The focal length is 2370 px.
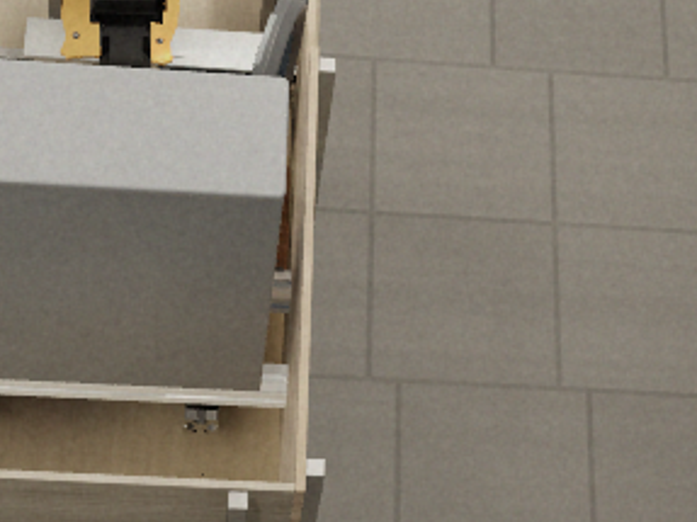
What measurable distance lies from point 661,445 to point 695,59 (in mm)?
752

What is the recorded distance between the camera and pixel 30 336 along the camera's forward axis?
8.525 feet

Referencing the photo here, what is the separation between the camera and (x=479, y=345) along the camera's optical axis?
3.791 meters

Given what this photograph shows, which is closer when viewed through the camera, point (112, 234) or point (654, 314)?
point (112, 234)

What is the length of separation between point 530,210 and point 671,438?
1.512 ft

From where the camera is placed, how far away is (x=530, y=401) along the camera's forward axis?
3750 mm

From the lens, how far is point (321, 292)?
381.5 centimetres

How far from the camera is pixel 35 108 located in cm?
235.3

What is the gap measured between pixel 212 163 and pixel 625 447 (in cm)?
154.8

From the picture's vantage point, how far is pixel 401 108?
400.1 cm

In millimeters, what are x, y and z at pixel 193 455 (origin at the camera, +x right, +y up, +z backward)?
(-186, -232, -2853)

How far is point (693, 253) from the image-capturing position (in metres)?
3.909

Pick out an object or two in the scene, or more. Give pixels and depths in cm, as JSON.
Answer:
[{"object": "washing machine door", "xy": [275, 59], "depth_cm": 258.3}]

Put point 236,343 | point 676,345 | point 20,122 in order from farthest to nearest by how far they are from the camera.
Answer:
1. point 676,345
2. point 236,343
3. point 20,122

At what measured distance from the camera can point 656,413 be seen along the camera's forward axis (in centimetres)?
375.8

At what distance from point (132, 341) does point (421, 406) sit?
118.7 centimetres

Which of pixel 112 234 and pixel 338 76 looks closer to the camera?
pixel 112 234

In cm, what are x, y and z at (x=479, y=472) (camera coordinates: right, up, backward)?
(20.4, -32.9, -368.3)
